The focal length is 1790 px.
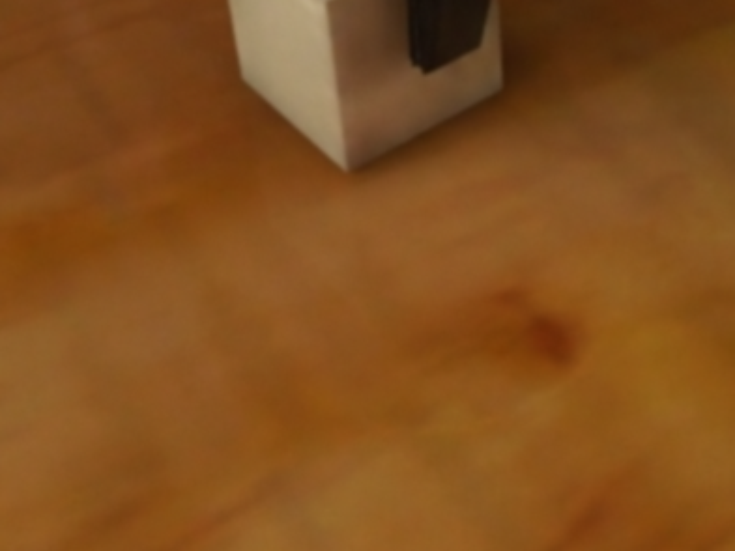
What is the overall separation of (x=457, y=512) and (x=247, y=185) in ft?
0.441

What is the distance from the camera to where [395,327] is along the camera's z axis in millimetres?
478

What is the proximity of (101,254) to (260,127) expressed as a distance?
0.067 meters

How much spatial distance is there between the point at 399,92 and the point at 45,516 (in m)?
0.160

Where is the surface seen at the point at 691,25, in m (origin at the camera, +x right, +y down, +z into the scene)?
(0.102, -0.079, 0.557)

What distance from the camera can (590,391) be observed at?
45.7cm

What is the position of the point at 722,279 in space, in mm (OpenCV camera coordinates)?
(95, 1, 480)

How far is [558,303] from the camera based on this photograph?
0.479 metres

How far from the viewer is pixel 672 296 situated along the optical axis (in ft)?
1.566

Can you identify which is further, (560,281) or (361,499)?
(560,281)

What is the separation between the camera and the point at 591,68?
547 mm

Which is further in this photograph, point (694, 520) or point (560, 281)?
point (560, 281)

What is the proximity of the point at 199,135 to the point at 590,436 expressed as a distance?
164 millimetres

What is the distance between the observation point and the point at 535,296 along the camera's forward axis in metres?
0.482

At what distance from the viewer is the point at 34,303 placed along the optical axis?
497 mm

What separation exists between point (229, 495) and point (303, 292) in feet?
0.230

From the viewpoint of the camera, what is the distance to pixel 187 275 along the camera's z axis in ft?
1.638

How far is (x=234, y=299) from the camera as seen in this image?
0.491 meters

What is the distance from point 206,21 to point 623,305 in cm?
18.4

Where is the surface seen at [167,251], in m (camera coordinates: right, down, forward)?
(-0.057, -0.007, 0.507)
